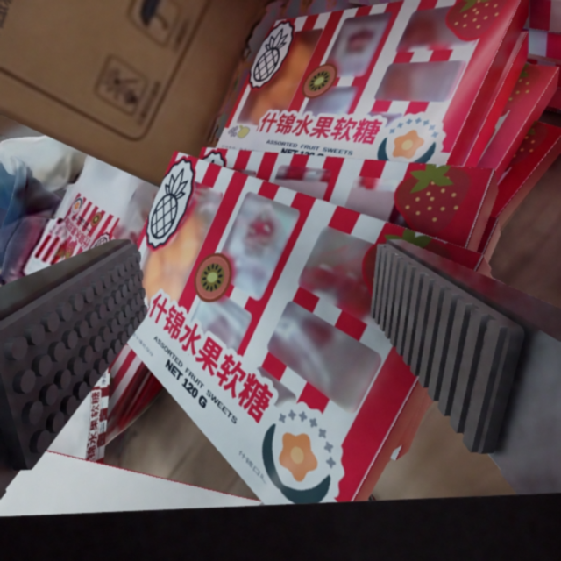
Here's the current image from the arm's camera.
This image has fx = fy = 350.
### Compute the distance along the gripper's forward axis from the finger tips to the snack box at (481, 135). In cm, please.
12.6

### What distance along the pointing axis separates the jaws from the spot at (195, 35)? In cm, please.
23.0

### The spot at (139, 20) closer than 47 cm to the fingertips?
yes

### The gripper must shift which way to line up with the snack box at (481, 135), left or right?
right

